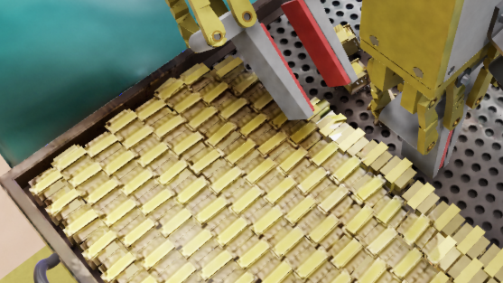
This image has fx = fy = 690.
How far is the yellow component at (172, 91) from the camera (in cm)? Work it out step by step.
Actual span ≈ 1.7 cm
Edge pixels: (164, 101), (182, 81)
Apparent span = √((182 − 164)² + (101 − 81)²) = 27 px
Depth = focal length × actual span / apparent span = 690 × 1.7 / 27 = 43.4 cm
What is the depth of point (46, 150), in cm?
38.7
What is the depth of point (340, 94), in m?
0.431
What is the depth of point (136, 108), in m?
0.420
